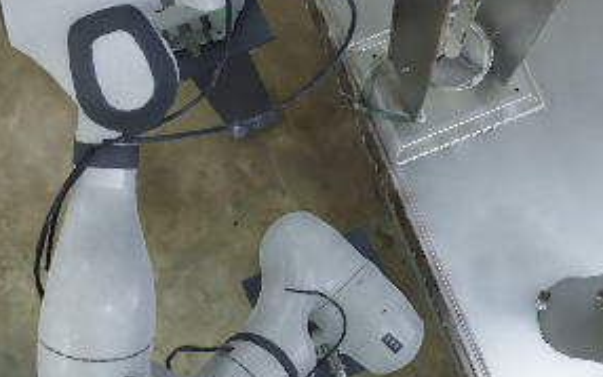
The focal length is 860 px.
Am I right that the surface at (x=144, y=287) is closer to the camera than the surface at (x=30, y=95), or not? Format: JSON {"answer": true}
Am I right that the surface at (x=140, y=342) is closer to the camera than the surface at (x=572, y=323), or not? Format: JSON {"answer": true}
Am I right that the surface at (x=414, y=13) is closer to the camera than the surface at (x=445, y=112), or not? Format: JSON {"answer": true}
